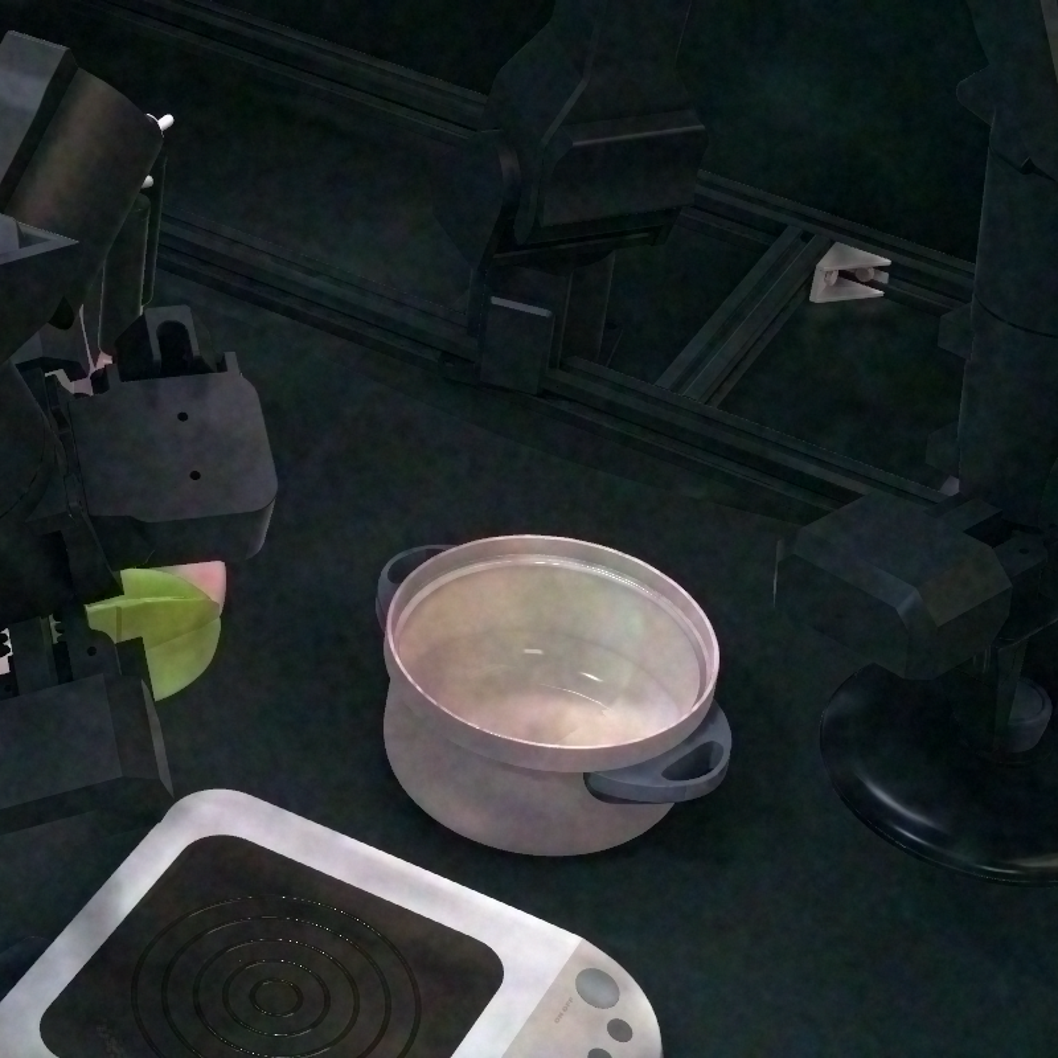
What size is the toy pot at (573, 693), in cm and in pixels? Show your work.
Physical size ≈ 11.3 cm
Opposite edges: (386, 705), (715, 684)
Apparent size = sqrt((715 - 386)^2 + (705 - 684)^2) = 330 px
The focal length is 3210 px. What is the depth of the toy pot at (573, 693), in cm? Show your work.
Depth = focal length * physical size / apparent size = 3210 * 11.3 / 330 = 109.9 cm
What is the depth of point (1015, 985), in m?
1.066
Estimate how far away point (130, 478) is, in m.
0.931
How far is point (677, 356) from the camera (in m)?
1.313
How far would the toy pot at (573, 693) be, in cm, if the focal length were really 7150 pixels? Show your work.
Depth = focal length * physical size / apparent size = 7150 * 11.3 / 330 = 244.8 cm
